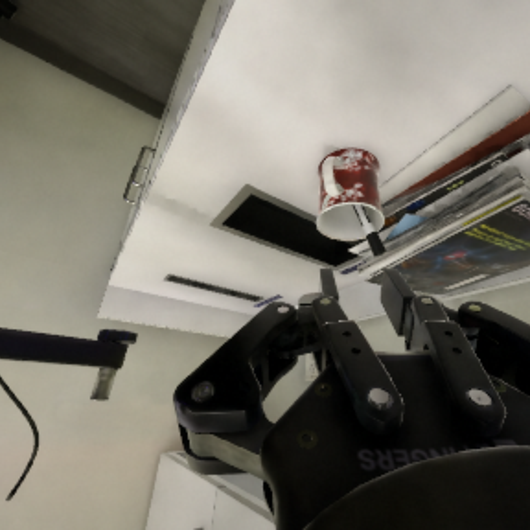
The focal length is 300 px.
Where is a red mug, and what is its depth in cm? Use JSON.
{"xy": [354, 172], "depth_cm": 38.7}
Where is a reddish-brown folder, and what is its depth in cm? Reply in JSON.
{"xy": [475, 153], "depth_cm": 38.6}
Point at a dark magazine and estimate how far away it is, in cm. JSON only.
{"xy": [519, 229], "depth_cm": 37.0}
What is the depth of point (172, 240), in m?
0.660
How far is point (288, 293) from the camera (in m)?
0.966
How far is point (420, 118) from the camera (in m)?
0.357
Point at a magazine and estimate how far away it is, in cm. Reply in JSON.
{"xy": [422, 201], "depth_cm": 43.6}
